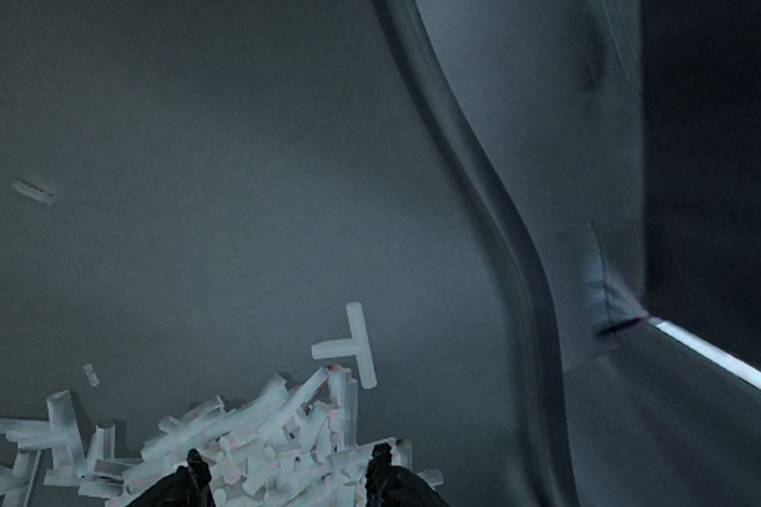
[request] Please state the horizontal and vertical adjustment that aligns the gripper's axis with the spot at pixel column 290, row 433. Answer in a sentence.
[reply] To center the spot at pixel column 290, row 433 on the tool axis, the gripper moves 0.2 centimeters left and 1.2 centimeters down.
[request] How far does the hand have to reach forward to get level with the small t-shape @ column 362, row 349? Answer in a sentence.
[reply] The axial distance from the jaws to the small t-shape @ column 362, row 349 is 3.4 centimeters.
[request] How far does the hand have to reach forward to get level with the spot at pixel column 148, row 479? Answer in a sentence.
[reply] The axial distance from the jaws to the spot at pixel column 148, row 479 is 2.7 centimeters.
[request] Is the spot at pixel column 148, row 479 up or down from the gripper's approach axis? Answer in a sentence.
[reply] To aim directly at the spot at pixel column 148, row 479, the end effector must shift, in its own frame, down.
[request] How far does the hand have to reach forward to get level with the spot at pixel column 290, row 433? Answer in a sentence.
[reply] The axial distance from the jaws to the spot at pixel column 290, row 433 is 3.1 centimeters.
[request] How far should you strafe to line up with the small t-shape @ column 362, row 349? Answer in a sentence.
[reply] I need to move sideways to line up with the small t-shape @ column 362, row 349, and the move is 1.3 centimeters right.
